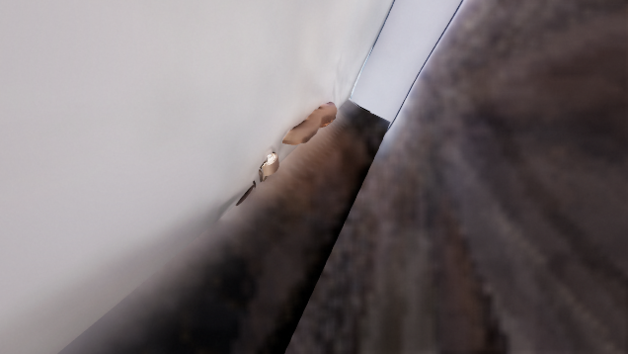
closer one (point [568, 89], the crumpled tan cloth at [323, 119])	Point [568, 89].
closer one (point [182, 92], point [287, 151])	Point [182, 92].
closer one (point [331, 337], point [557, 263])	Point [557, 263].
